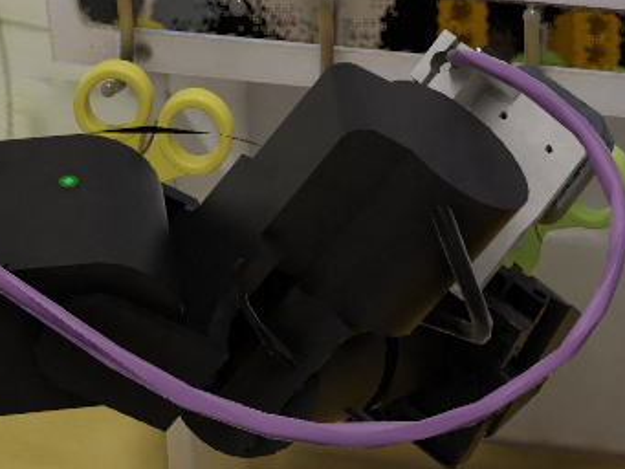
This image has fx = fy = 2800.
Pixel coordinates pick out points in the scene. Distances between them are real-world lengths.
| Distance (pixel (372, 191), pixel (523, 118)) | 5 inches |
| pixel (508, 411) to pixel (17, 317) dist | 9 inches |
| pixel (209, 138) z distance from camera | 47 inches |
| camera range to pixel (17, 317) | 33 inches |
